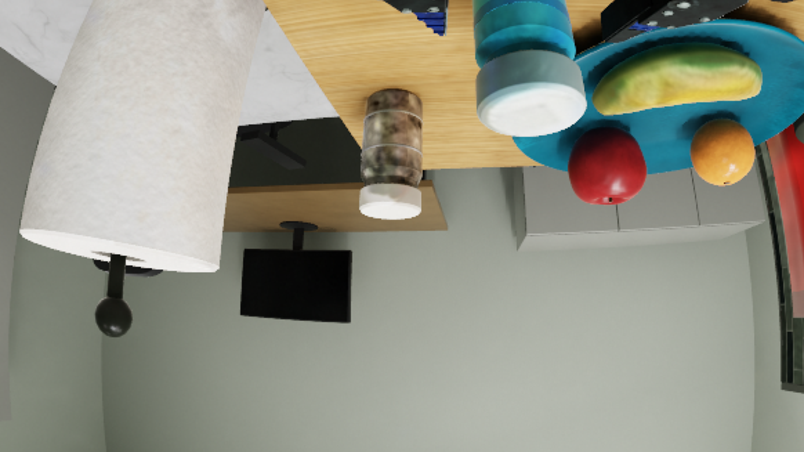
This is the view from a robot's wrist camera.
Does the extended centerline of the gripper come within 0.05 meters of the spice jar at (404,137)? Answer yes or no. no
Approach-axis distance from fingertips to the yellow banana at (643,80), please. approximately 0.051 meters
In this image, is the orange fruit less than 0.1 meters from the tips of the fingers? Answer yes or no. no
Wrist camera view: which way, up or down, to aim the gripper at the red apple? down
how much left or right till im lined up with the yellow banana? right: 0.082 meters
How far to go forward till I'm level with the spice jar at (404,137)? approximately 0.114 meters
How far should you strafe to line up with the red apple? right: 0.103 meters
